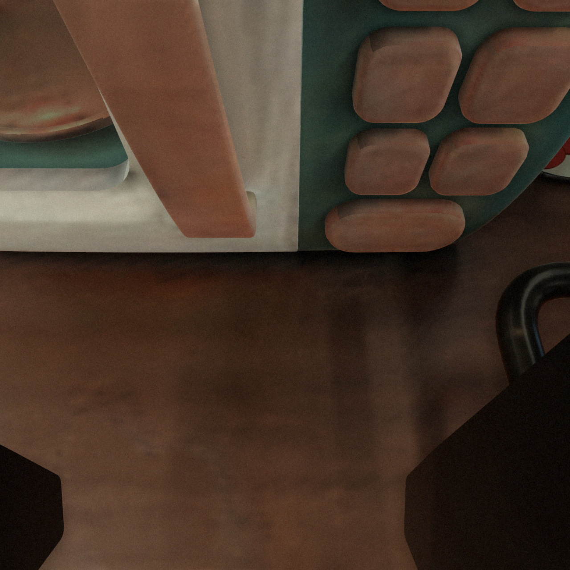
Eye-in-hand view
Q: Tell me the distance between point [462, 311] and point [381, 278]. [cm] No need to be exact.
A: Approximately 3 centimeters.
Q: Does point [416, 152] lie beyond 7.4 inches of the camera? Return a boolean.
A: false
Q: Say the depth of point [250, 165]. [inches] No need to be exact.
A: Approximately 4 inches.
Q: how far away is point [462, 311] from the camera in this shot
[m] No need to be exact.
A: Depth: 0.14 meters.
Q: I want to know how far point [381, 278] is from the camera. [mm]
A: That's 141 millimeters.
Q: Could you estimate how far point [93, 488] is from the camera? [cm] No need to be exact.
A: Depth: 11 centimeters.
